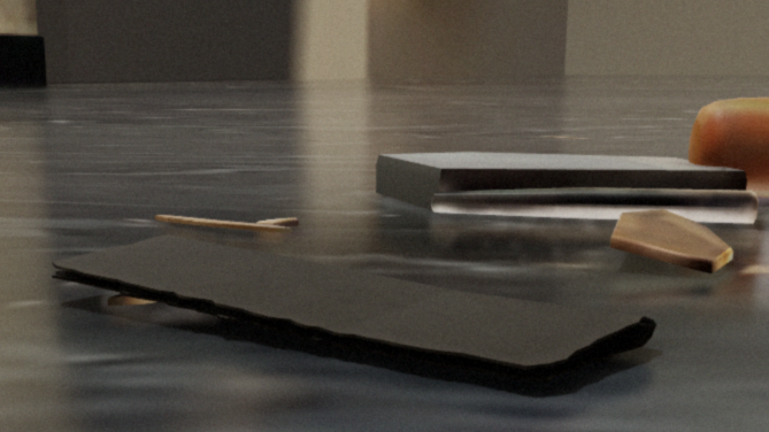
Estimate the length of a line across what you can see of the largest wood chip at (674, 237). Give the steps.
Actual size ~ 2.6 cm
Edges: (616, 223), (733, 253)
Size in pixels = sqrt((733 - 616)**2 + (253 - 223)**2) = 121 px
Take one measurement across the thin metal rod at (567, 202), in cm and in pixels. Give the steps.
Actual size ~ 8.9 cm
Edges: (431, 200), (757, 206)
Size in pixels = sqrt((757 - 431)**2 + (206 - 200)**2) = 326 px
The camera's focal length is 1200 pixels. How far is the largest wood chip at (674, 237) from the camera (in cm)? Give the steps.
Depth = focal length * actual size / size in pixels = 1200 * 2.6 / 121 = 25.8 cm
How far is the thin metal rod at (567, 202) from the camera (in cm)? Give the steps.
Depth = focal length * actual size / size in pixels = 1200 * 8.9 / 326 = 32.8 cm
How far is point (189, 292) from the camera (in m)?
0.20
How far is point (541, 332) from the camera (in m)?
0.17
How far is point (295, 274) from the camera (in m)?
0.21
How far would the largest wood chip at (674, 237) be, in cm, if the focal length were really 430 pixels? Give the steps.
Depth = focal length * actual size / size in pixels = 430 * 2.6 / 121 = 9.2 cm
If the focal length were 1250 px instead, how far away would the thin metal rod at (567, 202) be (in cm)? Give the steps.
Depth = focal length * actual size / size in pixels = 1250 * 8.9 / 326 = 34.1 cm
